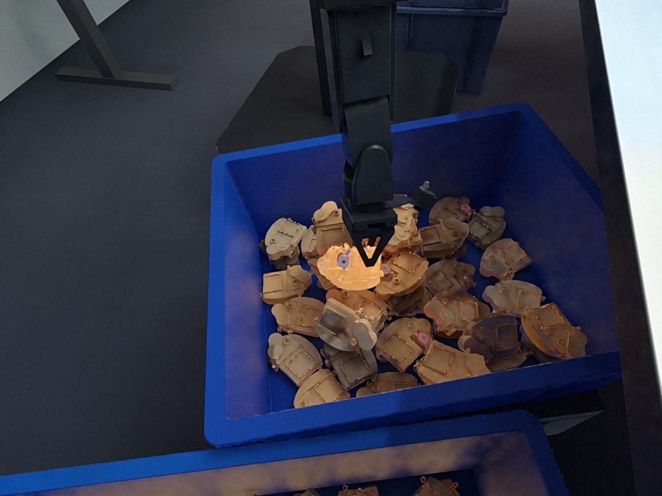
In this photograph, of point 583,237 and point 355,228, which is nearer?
point 355,228

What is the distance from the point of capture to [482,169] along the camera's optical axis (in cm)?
83.8

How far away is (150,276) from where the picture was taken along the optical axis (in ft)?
3.699

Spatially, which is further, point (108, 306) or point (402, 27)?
point (402, 27)

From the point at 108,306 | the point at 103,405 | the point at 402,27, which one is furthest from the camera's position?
the point at 402,27

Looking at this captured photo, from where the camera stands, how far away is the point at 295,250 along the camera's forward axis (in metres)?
0.823

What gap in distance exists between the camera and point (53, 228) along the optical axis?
4.192 ft

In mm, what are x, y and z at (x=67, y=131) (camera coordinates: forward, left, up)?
(1605, 1101, 487)

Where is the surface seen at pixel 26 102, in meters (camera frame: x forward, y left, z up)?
(1.775, 1.408, 0.673)

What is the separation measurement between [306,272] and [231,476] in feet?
1.299

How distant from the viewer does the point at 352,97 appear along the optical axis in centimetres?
46.6

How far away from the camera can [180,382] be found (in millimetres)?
933

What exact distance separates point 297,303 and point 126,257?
706mm

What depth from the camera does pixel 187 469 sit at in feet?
1.444

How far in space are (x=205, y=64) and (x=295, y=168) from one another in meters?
1.392

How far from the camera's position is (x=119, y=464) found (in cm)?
45.0

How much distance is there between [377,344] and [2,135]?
73.84 inches
